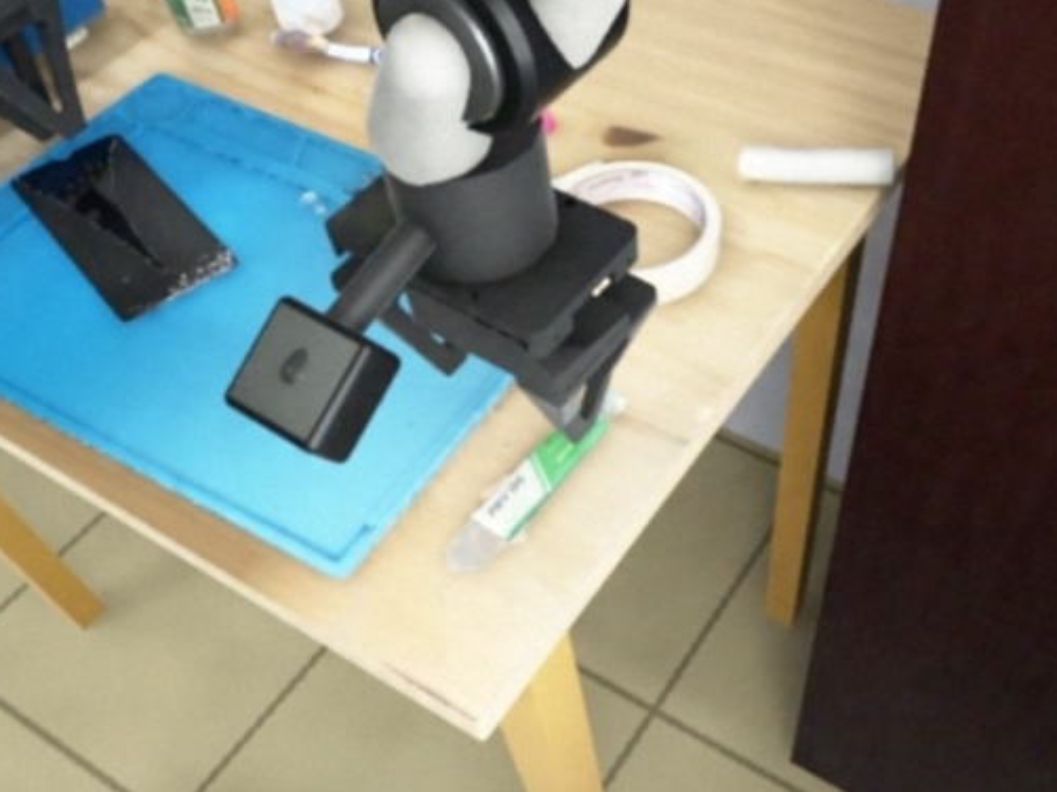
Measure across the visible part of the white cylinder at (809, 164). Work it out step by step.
Real size ≈ 9.2 cm
Endpoints: (739, 162), (894, 168)
Apparent size = √((894 - 739)² + (168 - 162)²) = 155 px
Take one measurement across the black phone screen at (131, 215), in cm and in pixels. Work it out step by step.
Real size ≈ 7.4 cm
Endpoints: (73, 263), (168, 186)
Apparent size = √((168 - 73)² + (263 - 186)²) = 122 px
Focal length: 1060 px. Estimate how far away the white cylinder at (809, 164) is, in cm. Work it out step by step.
Depth = focal length × real size / apparent size = 1060 × 9.2 / 155 = 62.9 cm
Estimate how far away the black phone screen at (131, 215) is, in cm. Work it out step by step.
Depth = focal length × real size / apparent size = 1060 × 7.4 / 122 = 64.3 cm
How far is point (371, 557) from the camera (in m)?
0.496
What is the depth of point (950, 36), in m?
0.505
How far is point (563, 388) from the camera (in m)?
0.380
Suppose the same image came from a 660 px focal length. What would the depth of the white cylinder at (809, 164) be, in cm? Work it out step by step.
Depth = focal length × real size / apparent size = 660 × 9.2 / 155 = 39.2 cm
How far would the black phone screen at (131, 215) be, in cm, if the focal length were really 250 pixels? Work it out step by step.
Depth = focal length × real size / apparent size = 250 × 7.4 / 122 = 15.2 cm
